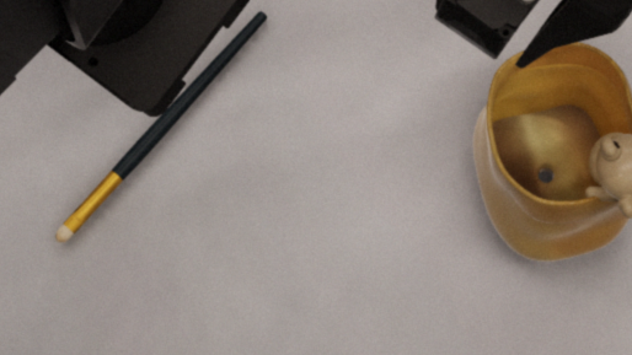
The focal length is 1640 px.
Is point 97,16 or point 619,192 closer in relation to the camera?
point 97,16

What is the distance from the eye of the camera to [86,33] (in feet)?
1.863

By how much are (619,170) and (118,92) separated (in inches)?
8.22

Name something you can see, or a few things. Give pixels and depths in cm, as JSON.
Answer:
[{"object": "makeup brush", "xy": [70, 224], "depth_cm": 77.6}, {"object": "mustard yellow holder", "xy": [587, 90], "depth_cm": 76.7}]

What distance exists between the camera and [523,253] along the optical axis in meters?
0.751

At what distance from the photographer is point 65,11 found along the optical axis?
553 mm

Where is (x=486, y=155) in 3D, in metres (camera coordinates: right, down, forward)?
(0.077, -0.010, 0.738)

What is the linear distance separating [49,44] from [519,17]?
0.681 ft

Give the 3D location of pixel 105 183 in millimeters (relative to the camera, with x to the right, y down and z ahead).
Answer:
(-100, 3, 779)

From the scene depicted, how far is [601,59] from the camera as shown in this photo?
71.9 cm

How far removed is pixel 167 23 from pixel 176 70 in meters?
0.019

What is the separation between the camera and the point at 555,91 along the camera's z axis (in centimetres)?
77.3

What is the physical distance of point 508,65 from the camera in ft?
2.352

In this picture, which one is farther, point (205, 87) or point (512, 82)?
point (205, 87)

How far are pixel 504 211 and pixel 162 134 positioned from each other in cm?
17.0

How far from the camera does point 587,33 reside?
1.986ft

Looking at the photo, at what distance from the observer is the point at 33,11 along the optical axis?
1.784 feet
